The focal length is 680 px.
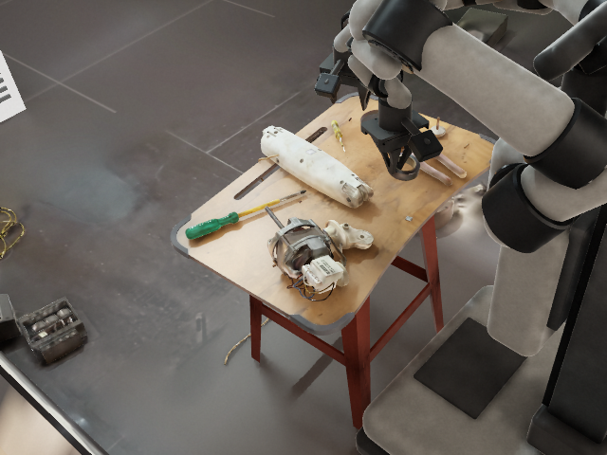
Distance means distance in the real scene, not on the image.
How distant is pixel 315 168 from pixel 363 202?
0.370ft

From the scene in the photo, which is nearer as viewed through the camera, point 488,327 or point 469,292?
point 488,327

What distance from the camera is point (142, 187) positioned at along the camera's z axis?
7.166 ft

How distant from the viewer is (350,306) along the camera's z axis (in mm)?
1101

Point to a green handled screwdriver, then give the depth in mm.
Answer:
(198, 232), 1232 mm

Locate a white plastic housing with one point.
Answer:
[343,189]

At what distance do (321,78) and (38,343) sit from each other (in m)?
0.97

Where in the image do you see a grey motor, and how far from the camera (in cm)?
(314, 263), 105.8 cm

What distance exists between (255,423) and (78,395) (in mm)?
445

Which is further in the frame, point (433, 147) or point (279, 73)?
point (279, 73)

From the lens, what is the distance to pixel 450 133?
1414 millimetres

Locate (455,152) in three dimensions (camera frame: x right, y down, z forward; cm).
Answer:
(30.8, -15.2, 136.7)

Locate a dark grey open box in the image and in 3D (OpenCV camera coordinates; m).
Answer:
[58, 338], at (-0.618, 0.281, 1.704)

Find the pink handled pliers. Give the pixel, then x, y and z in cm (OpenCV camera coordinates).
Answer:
(432,172), at (25.0, -10.7, 130.6)

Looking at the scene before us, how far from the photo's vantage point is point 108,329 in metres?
1.77

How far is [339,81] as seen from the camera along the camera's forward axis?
1317mm

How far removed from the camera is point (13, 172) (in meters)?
2.30

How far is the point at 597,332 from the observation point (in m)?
1.00

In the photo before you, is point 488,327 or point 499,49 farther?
point 499,49

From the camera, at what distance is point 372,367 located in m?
1.62

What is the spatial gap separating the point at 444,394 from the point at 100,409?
80.9cm

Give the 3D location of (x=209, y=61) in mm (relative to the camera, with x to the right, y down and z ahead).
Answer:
(-382, -673, 2734)
